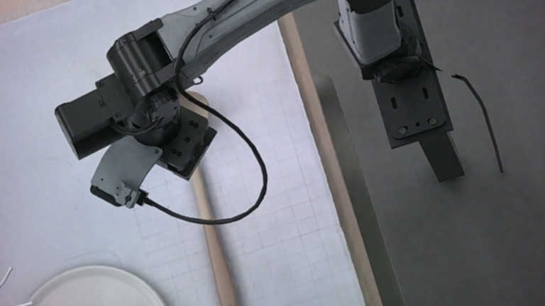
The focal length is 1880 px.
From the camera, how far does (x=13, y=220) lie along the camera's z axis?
2.39 meters

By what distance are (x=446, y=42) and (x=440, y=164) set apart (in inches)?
10.31

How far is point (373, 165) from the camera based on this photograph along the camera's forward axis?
2.98 metres

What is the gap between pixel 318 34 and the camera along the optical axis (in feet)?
9.99

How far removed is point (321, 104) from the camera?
2.43 meters

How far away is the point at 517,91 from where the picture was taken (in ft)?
9.72

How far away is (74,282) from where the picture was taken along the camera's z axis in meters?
2.35

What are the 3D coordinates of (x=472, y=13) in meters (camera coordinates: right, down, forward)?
(0.320, -0.224, 3.005)

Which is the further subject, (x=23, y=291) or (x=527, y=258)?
(x=527, y=258)

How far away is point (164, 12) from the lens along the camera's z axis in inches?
94.99

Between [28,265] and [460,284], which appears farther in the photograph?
[460,284]

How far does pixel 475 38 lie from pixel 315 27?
26.0 centimetres

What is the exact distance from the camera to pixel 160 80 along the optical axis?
74.76 inches

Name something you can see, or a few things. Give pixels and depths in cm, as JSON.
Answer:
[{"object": "ladle", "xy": [221, 272], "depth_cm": 230.8}]

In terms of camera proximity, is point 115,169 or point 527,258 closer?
point 115,169

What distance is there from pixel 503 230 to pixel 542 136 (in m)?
0.16

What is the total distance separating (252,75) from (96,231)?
27.7 centimetres

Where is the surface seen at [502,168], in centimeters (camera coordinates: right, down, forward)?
(35.7, 2.5, 292.1)
